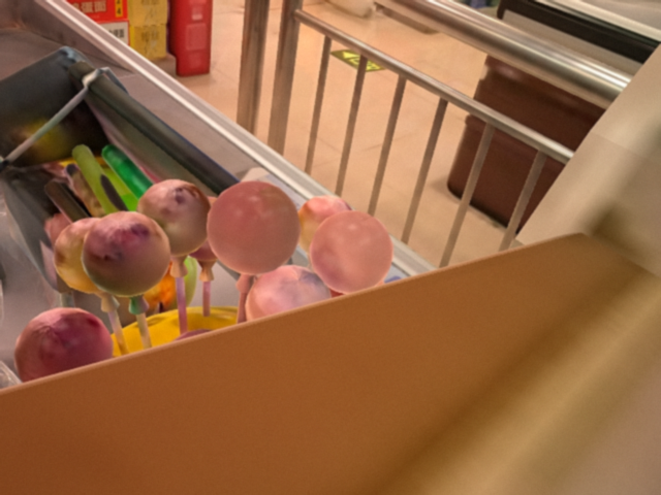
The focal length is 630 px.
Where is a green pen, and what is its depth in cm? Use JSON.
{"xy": [125, 163], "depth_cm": 36.6}
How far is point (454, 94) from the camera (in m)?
1.507
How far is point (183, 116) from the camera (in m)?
0.962
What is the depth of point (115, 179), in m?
0.378
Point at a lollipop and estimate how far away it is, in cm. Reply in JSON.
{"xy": [135, 260], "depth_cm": 19.3}
